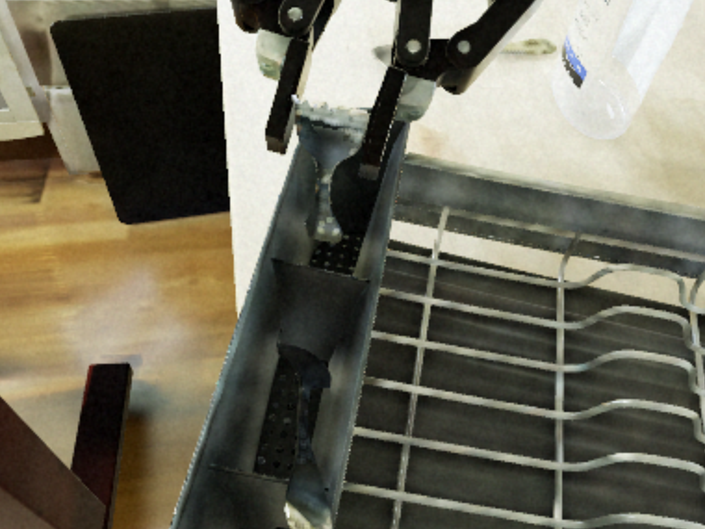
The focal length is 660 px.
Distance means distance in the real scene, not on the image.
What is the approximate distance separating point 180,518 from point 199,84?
126.3 cm

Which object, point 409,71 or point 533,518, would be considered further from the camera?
point 533,518

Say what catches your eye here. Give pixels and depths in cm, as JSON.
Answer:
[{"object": "clear soap pump bottle", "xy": [624, 10], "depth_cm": 48.2}]

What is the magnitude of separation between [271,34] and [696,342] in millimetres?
325

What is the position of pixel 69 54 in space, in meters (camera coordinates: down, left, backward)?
(-0.383, 0.512, -1.275)

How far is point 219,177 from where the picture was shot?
159.1cm

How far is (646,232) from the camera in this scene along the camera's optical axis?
398 mm

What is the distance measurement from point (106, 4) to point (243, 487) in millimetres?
1276

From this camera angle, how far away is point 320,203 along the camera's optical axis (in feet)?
0.991

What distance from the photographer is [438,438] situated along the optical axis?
0.365 meters

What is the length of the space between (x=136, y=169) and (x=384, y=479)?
1.307m

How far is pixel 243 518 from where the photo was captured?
30.4 cm

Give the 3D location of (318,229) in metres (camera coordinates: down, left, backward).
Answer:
(-0.019, 0.018, -0.363)

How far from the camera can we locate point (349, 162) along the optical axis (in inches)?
14.76

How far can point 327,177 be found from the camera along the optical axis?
0.271 meters

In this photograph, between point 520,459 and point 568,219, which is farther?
point 568,219

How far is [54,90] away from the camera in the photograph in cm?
147.1

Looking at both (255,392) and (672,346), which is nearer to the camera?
(255,392)
